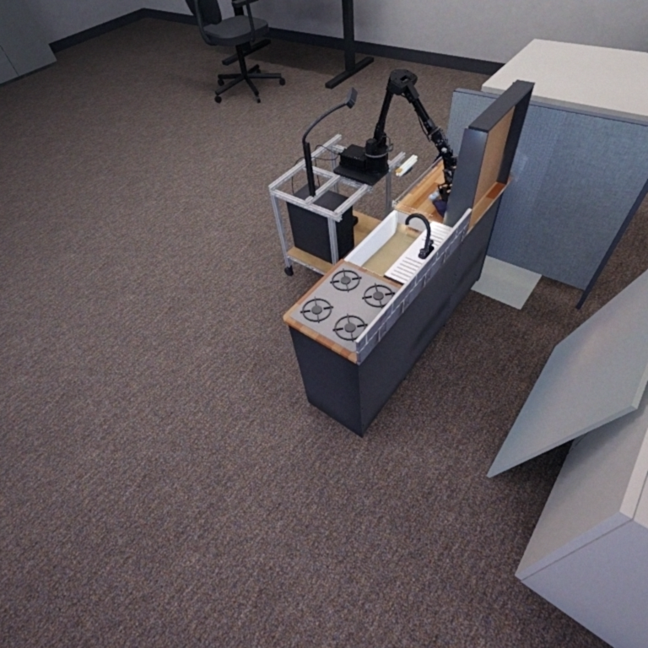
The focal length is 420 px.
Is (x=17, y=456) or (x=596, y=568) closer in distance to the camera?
(x=596, y=568)

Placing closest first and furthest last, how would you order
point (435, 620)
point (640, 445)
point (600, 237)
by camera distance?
point (640, 445)
point (435, 620)
point (600, 237)

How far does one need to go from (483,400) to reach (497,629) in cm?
72.8

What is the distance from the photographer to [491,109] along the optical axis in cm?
122.9

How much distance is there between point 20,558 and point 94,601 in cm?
32.8

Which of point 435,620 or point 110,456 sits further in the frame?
point 110,456

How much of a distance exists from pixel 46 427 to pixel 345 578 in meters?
1.338

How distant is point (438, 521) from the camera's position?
1355 millimetres

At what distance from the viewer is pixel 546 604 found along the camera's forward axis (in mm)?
1193

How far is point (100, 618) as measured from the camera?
1.277m

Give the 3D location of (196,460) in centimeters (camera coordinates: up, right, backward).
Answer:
(-51.4, -48.2, -156.7)

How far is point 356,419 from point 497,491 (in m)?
0.524

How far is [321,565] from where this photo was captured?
4.292 feet

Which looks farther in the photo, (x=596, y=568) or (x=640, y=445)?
(x=596, y=568)

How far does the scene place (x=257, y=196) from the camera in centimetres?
263.2

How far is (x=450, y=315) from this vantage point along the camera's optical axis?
185.0 centimetres

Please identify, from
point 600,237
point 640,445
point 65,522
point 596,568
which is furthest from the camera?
point 600,237

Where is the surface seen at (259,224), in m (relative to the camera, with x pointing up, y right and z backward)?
(0.583, -0.380, -2.443)

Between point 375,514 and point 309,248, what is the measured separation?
1.161 m

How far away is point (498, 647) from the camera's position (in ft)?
3.751

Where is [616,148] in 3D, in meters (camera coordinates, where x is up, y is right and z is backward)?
(0.586, 0.974, -1.384)

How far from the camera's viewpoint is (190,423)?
1.668 meters

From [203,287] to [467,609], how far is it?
5.704 feet
